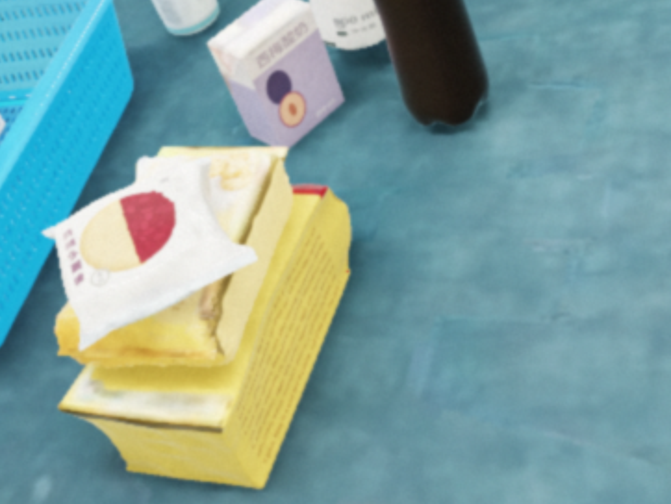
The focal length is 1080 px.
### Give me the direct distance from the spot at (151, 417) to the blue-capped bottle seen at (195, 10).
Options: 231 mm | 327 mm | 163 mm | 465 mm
465 mm

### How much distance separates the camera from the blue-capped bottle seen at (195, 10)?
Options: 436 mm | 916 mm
916 mm

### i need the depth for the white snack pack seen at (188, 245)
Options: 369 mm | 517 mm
517 mm

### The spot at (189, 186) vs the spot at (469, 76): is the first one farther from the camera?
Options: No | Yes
No

